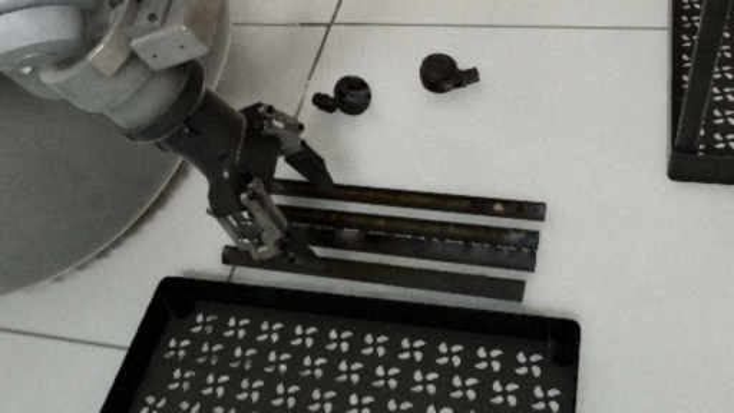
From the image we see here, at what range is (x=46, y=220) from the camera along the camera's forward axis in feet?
2.087

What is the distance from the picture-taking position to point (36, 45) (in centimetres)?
40.1

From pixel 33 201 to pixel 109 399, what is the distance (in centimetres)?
17.1

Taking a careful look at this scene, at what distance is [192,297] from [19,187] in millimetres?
180

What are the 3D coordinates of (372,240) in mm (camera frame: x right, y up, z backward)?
(5, -31, -693)

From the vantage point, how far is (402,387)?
614mm

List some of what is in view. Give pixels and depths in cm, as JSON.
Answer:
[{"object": "black tray", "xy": [360, 313], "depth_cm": 65.3}, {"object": "black caster", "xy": [447, 79], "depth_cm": 80.0}, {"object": "black pole", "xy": [297, 188], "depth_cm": 75.1}]

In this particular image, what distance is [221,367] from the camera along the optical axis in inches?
25.76

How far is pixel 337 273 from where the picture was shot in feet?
2.234

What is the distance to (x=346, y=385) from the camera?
62.4 cm

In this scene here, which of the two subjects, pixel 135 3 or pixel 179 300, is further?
pixel 179 300

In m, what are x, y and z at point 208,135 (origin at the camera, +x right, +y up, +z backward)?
(-0.104, 0.046, -0.501)

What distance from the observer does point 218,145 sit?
1.666ft

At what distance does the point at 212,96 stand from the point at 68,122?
175 mm

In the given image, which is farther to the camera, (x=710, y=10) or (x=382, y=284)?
(x=382, y=284)

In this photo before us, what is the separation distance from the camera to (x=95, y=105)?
45.3 centimetres

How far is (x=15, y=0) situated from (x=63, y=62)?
0.072 m

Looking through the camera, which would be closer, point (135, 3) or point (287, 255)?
point (135, 3)
